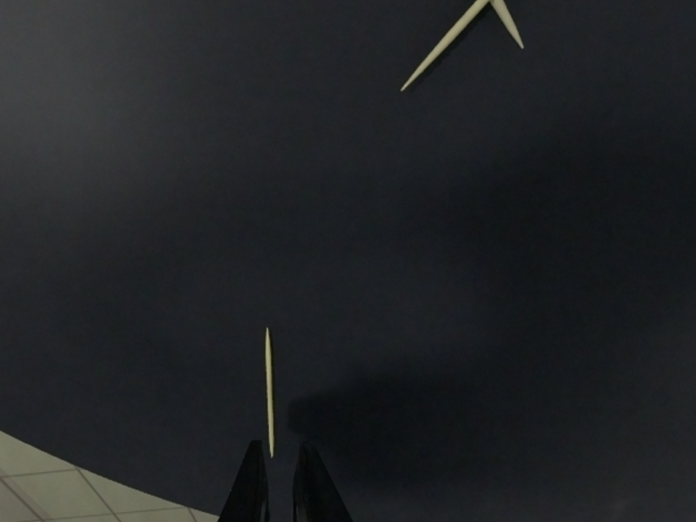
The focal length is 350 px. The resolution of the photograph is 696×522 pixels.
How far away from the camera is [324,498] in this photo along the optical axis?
7.0 cm

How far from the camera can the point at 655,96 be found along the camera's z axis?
9.4 cm

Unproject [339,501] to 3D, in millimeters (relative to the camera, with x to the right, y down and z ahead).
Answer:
(-3, 54, 70)

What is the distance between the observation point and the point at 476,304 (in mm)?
107

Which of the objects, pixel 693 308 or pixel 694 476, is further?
pixel 694 476

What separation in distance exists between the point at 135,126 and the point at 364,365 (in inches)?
3.48

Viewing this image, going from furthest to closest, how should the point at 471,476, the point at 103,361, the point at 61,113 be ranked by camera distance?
the point at 471,476 > the point at 103,361 > the point at 61,113

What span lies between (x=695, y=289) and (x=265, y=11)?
129mm

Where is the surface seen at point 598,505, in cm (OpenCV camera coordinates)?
(10.6, 11.2, 16.7)

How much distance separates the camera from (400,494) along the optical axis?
0.470 ft

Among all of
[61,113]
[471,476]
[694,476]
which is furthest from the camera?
[694,476]

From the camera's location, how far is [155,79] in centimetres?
6.9

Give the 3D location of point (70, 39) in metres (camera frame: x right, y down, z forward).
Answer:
(-0.054, -0.041, 0.063)

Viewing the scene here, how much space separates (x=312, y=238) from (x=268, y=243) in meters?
0.01

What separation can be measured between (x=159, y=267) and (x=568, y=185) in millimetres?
99

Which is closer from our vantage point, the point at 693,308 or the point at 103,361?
the point at 103,361

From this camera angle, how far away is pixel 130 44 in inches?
2.60

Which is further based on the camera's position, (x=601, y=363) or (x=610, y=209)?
(x=601, y=363)

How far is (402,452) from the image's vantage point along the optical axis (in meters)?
0.13

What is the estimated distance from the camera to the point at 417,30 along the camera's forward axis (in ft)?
0.26

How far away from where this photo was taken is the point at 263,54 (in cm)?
7.3

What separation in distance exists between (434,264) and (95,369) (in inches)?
4.17

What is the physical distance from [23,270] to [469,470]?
171mm
